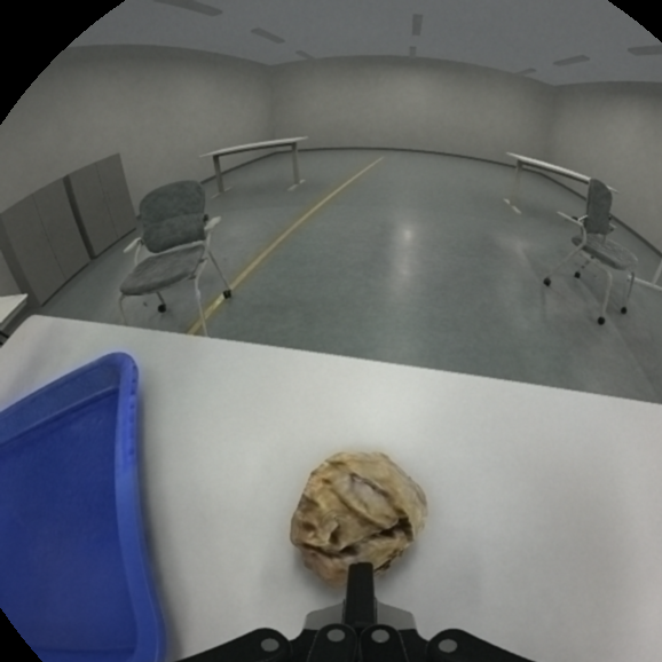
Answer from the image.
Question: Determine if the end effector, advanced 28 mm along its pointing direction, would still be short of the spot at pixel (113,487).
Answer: Yes

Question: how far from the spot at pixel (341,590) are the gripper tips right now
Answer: 54 mm

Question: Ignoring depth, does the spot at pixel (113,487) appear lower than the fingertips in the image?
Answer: No

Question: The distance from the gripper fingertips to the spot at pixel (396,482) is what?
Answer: 54 mm

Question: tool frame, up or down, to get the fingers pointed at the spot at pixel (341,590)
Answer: Down

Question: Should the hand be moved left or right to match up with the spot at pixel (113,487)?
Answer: Left

